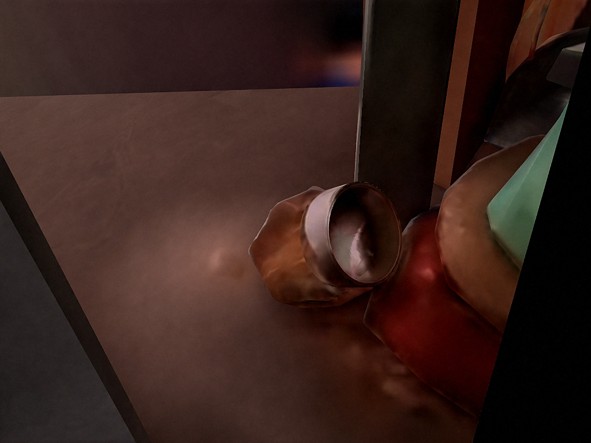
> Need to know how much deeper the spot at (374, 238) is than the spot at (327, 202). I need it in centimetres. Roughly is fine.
7
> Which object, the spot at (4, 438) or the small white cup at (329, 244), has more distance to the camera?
small white cup at (329, 244)
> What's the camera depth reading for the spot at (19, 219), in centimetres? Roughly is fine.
15
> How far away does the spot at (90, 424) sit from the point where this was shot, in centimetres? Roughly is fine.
19
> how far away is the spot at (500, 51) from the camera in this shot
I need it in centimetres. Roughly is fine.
69
